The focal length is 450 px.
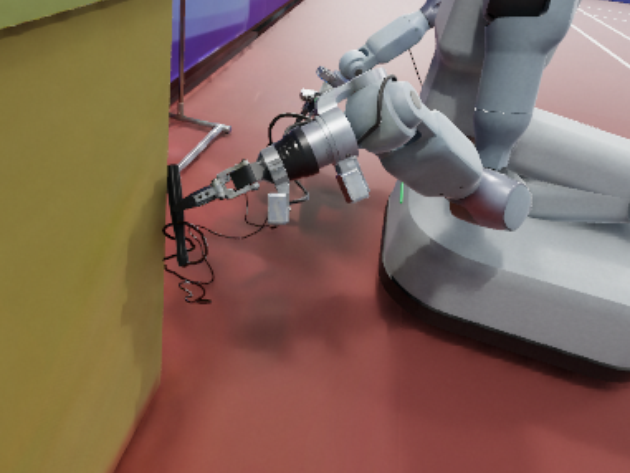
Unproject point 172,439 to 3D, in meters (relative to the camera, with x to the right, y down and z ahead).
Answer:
(-0.265, 0.353, 0.794)

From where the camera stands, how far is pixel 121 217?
0.477 m

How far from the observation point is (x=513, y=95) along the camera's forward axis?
2.582ft

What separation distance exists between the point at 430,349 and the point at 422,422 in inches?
7.60

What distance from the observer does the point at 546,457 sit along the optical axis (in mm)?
982

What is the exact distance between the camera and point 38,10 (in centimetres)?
23.0

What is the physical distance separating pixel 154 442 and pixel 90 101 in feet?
2.123

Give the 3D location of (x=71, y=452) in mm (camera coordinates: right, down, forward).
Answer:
(-307, 264, 531)

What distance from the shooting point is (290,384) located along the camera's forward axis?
94.6 cm

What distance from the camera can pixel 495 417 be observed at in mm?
1021

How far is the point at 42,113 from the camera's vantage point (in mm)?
293

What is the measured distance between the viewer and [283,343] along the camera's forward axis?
102.1 centimetres

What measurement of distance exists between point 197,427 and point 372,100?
641 millimetres

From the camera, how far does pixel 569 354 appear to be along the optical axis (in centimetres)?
108.4

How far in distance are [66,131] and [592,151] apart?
1.042 m

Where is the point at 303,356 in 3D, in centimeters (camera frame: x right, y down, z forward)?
(-4.5, 25.1, 100.8)
